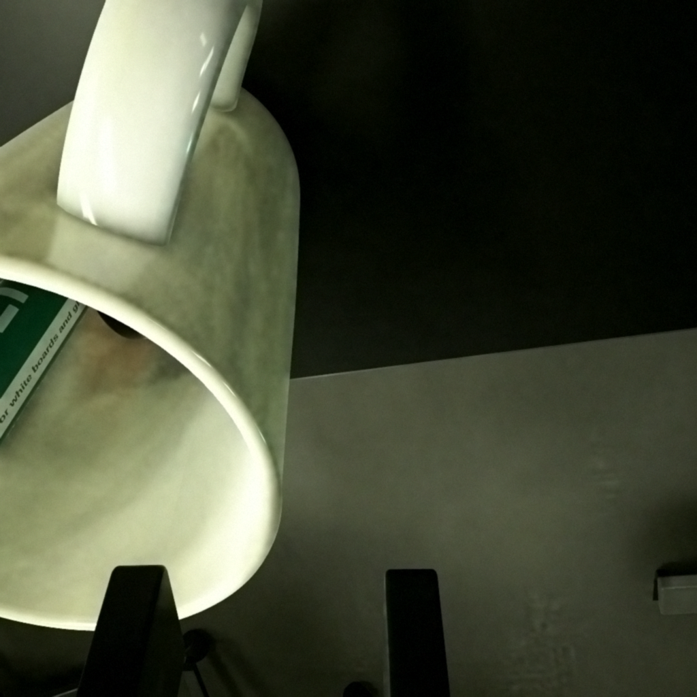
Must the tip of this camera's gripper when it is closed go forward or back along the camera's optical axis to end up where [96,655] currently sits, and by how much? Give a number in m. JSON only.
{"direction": "back", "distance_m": 0.018}

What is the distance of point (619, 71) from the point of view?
0.18 metres

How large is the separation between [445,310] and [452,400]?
993 mm

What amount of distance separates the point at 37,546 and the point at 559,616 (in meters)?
1.53

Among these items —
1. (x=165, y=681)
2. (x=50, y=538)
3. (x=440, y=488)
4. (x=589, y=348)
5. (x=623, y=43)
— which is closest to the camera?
(x=165, y=681)

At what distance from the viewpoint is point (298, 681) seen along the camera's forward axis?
1748mm

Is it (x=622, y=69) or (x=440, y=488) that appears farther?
(x=440, y=488)

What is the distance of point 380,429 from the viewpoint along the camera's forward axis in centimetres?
125.6

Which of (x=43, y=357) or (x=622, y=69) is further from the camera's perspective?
(x=622, y=69)

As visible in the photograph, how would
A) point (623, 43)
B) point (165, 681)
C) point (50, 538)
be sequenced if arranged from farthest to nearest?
1. point (623, 43)
2. point (50, 538)
3. point (165, 681)

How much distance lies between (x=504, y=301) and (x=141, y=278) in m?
0.14

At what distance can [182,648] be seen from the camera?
0.11 meters

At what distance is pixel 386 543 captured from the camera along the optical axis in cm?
142.9

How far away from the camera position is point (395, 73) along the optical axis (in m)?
0.19

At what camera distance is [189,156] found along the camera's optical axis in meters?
0.11

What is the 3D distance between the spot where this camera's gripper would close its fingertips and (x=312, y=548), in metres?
1.39

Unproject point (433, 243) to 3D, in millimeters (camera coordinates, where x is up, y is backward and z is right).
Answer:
(29, -213, 23)

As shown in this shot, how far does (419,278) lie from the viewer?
8.68 inches

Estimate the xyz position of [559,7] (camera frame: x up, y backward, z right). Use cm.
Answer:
(7.6, -17.4, 4.7)

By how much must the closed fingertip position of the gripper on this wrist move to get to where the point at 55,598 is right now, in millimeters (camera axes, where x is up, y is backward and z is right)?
(-13, -40, -46)

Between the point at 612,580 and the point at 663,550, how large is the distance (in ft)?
0.39

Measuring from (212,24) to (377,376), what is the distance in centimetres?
108.9

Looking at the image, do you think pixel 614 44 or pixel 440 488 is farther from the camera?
pixel 440 488

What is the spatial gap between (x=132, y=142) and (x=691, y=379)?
1170 millimetres

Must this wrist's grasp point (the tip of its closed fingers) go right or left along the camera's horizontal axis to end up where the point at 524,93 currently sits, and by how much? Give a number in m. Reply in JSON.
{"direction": "right", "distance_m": 0.052}

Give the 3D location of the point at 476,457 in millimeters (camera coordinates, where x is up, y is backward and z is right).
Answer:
(-179, -1277, 209)

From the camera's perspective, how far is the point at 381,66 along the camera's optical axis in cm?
18.5
